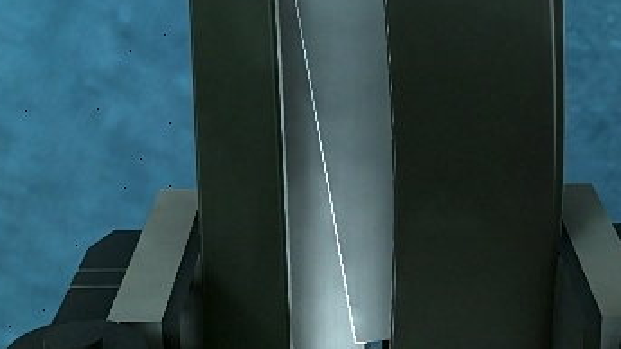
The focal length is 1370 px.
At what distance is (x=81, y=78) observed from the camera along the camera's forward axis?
0.386 meters

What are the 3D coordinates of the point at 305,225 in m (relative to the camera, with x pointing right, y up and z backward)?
(-0.001, -0.005, -0.142)

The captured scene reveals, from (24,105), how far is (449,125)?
277 mm

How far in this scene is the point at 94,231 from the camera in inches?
15.73

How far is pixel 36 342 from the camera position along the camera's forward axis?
0.119 metres

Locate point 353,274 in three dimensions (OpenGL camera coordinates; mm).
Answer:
(5, -10, -144)

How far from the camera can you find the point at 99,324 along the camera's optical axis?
0.400 ft

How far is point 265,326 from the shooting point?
0.140m

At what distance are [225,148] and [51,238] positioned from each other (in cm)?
27.8

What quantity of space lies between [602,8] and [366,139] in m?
0.236

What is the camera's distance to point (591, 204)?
14.8 cm

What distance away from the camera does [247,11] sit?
0.128 meters

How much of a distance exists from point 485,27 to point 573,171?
25.2cm

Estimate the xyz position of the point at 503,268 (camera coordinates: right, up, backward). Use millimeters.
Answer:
(19, -9, -137)

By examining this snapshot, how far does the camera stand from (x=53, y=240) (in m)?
0.402

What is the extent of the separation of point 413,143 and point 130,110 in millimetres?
262

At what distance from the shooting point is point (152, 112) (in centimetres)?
38.6
